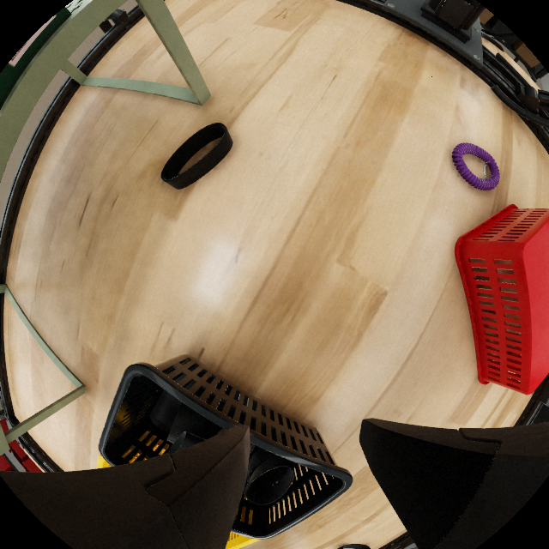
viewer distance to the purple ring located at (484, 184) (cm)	13
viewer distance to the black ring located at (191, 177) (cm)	15
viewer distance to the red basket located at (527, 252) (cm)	8
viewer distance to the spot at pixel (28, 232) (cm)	17
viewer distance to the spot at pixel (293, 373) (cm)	16
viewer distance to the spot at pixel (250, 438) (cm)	10
